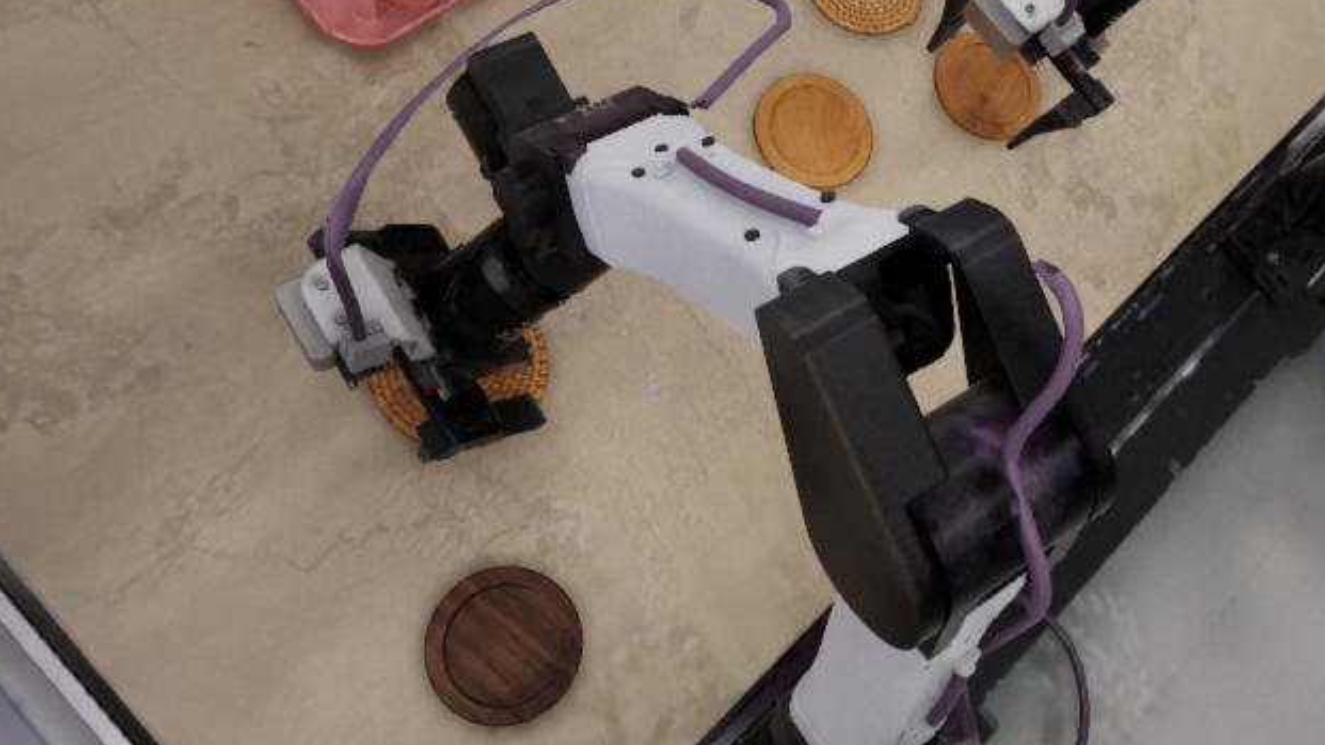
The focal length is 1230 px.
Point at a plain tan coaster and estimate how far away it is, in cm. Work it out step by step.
Position in the image: (801, 127)
Edge pixels: (768, 87), (857, 176)
Size in the image = sqrt((857 - 768)**2 + (176 - 87)**2) = 126 px
Real size ~ 9.1 cm
Distance from the camera = focal length * real size / size in the image = 1230 * 9.1 / 126 = 88.8 cm
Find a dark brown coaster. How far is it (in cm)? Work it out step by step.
Position in the image: (525, 664)
Edge pixels: (503, 565), (503, 727)
Size in the image = 727 - 565 = 162 px
Real size ~ 9.0 cm
Distance from the camera = focal length * real size / size in the image = 1230 * 9.0 / 162 = 68.3 cm
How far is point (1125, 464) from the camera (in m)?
0.887
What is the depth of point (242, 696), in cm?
67.1
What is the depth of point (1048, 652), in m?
0.823
